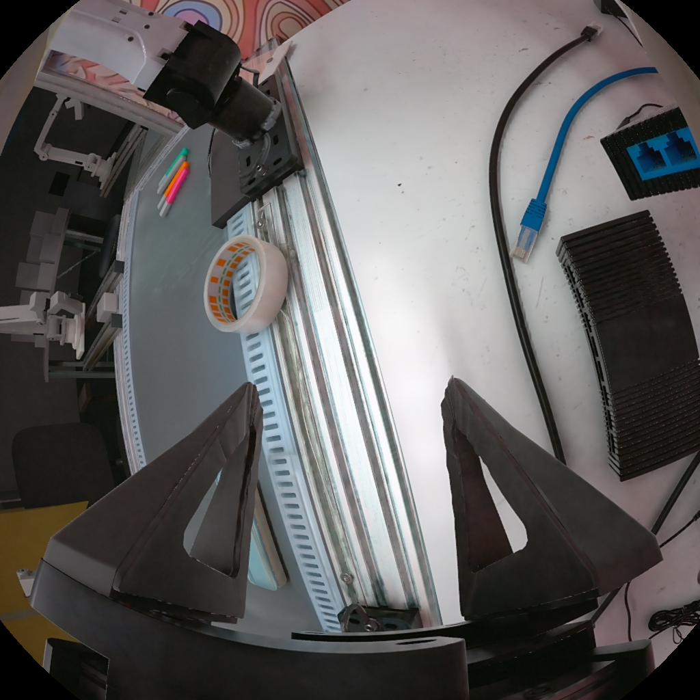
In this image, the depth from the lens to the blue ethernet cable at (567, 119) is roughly 134 millimeters.
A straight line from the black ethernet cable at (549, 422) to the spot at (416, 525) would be 127 millimeters long.
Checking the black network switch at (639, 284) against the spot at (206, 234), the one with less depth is the black network switch at (639, 284).
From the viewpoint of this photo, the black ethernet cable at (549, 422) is 149 millimeters away.
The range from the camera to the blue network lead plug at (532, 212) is 152 millimeters.
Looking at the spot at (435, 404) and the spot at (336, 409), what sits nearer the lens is the spot at (435, 404).
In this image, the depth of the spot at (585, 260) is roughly 124 millimeters.
